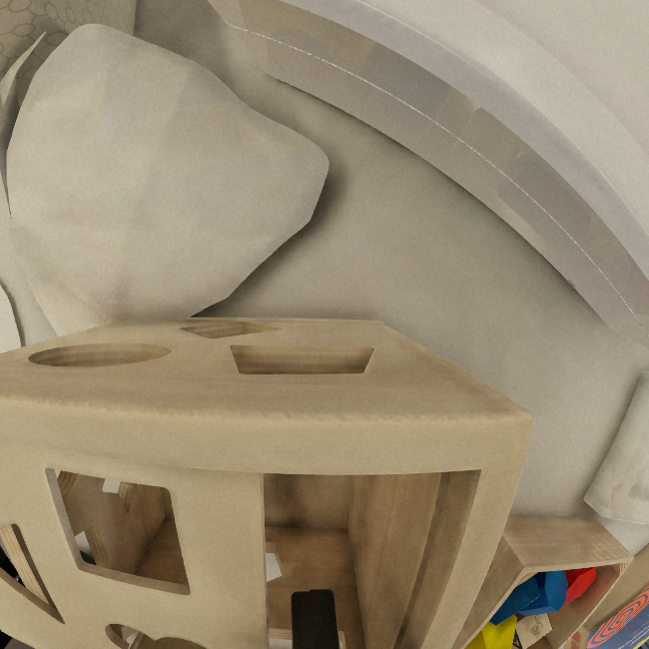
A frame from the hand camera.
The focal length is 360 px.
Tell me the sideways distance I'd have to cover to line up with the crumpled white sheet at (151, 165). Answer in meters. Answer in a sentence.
The left/right gap between the gripper fingers and the crumpled white sheet at (151, 165) measures 0.062 m left.

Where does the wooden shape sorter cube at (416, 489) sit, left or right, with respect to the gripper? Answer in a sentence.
From the hand's current position, the wooden shape sorter cube at (416, 489) is to the right.

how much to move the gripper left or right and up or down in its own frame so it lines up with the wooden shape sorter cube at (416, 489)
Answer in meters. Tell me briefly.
Shift 0.026 m right and 0.039 m up.

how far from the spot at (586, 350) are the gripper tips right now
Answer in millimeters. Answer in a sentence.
The spot at (586, 350) is located 228 mm from the end effector's fingertips.

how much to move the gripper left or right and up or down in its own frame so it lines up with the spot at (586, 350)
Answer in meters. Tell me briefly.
Move the gripper 0.190 m right and 0.055 m up.

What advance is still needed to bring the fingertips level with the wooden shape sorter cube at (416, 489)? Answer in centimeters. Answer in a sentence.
Depth-wise, along the approach, the wooden shape sorter cube at (416, 489) lies in front of the fingers by 0.6 cm.

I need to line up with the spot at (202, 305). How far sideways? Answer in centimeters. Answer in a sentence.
The horizontal offset in the image from the tool tip to the spot at (202, 305) is 5.1 cm left.

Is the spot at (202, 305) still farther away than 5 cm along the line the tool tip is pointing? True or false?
True

